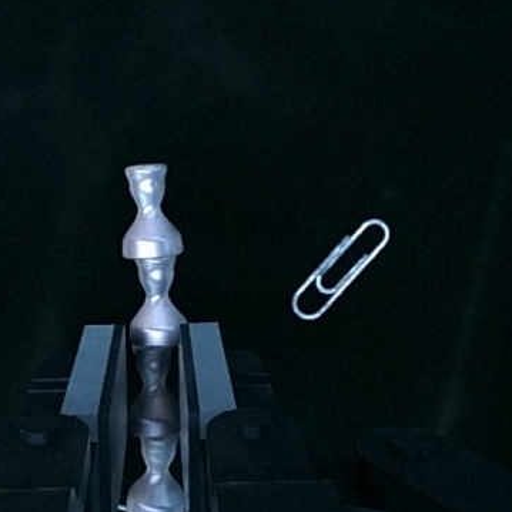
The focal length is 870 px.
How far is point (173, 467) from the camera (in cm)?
19.4
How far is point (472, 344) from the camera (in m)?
0.193
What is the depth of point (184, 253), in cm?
18.6
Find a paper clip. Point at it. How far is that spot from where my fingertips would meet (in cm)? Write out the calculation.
Where the fingertips would meet: pixel (152, 393), depth ≈ 14.9 cm
Paper clip: pixel (350, 278), depth ≈ 18.8 cm
Forward = object depth − fingertip depth = 18.8 − 14.9 = 3.9 cm
Right of the fingertips ≈ 4.0 cm
Down from the fingertips ≈ -1.4 cm
Straight-line distance = √(forward² + right² + down²) = √(3.9² + 4.0² + (-1.4)²) = 5.8 cm
